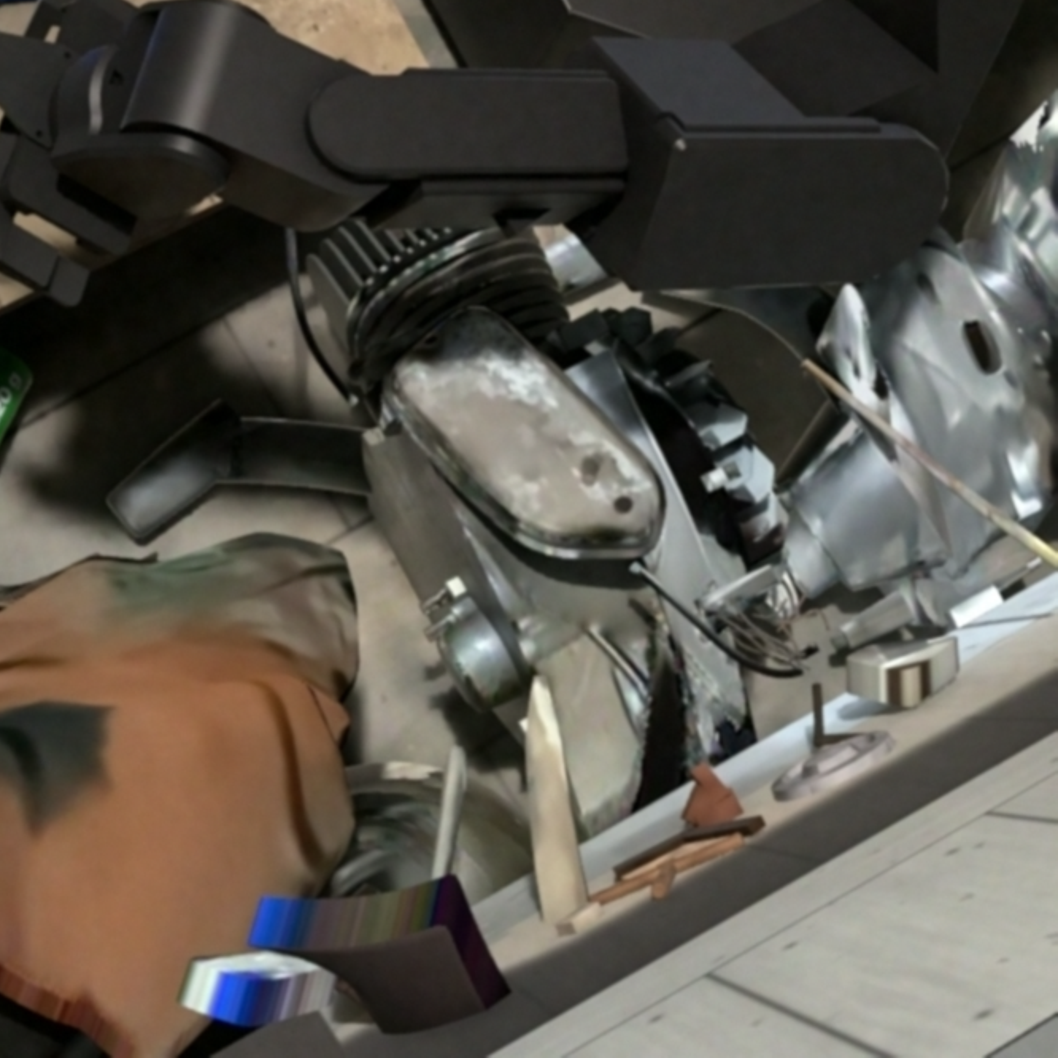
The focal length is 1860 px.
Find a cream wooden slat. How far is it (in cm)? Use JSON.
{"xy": [563, 879], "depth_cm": 81.4}
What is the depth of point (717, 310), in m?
1.343
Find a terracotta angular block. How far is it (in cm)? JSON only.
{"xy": [709, 798], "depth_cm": 84.1}
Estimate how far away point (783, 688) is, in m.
1.313
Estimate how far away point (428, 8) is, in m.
1.338
